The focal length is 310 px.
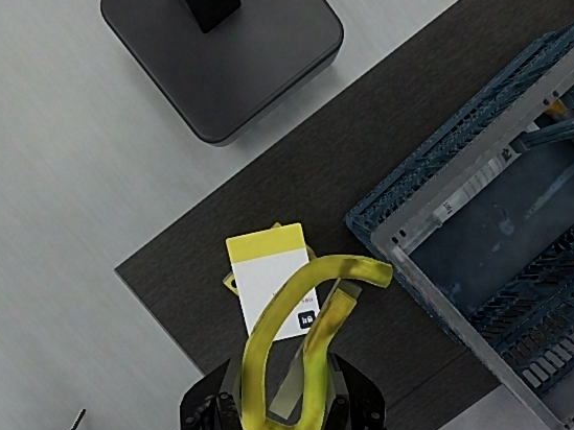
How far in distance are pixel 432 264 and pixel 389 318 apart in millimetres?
83

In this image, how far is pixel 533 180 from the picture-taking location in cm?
35.5

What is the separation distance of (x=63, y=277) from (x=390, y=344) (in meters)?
1.33

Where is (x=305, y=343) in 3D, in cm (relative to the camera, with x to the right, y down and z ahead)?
(1.0, 7.0, 17.1)

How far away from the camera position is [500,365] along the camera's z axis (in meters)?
0.22

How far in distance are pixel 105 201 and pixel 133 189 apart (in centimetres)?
12.1

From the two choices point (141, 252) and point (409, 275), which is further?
point (141, 252)

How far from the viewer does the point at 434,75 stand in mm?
348

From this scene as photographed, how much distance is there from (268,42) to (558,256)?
2.975 ft

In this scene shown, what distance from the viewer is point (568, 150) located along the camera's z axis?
0.35m

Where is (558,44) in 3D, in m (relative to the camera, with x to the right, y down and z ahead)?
(0.244, -0.153, 0.276)

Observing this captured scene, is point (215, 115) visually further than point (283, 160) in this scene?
Yes

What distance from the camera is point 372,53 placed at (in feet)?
3.80

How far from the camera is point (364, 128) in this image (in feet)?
1.16

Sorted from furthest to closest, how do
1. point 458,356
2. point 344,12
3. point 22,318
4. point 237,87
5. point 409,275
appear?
1. point 22,318
2. point 344,12
3. point 237,87
4. point 458,356
5. point 409,275

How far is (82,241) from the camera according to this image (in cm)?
122.3

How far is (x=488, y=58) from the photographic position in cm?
34.7

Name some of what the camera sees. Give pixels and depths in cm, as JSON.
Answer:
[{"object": "blue grey crate", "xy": [476, 248], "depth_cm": 36.3}]
